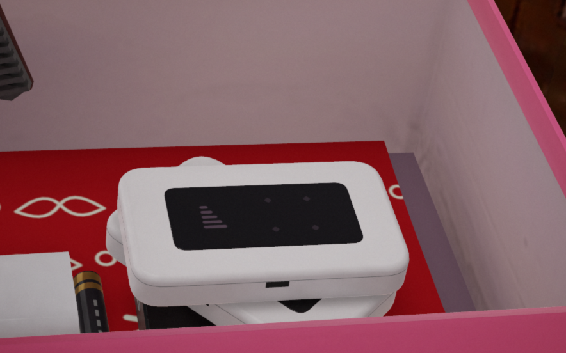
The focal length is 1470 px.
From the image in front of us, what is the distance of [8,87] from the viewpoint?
1.497 ft

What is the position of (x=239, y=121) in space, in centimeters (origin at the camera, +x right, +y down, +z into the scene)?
(-1.8, -2.3, 60.4)

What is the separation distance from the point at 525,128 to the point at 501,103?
0.024m

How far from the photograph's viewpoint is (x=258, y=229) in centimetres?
50.1

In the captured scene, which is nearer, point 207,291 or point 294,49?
point 207,291

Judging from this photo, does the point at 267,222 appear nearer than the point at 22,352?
No

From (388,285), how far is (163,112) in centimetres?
14.0

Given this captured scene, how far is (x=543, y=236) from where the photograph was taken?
19.72 inches

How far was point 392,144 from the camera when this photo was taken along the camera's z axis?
0.629 meters

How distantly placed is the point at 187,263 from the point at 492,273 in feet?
0.417

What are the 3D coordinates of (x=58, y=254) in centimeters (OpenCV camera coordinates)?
(-8.0, 2.8, 52.5)

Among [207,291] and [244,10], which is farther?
[244,10]

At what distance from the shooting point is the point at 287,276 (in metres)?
0.488

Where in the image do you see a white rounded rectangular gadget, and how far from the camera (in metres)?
[353,221], 0.511 metres

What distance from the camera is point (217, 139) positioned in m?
0.608

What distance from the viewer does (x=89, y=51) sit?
0.566 metres

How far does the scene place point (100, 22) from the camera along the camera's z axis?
0.558 meters

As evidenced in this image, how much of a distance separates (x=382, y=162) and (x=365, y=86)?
0.035m
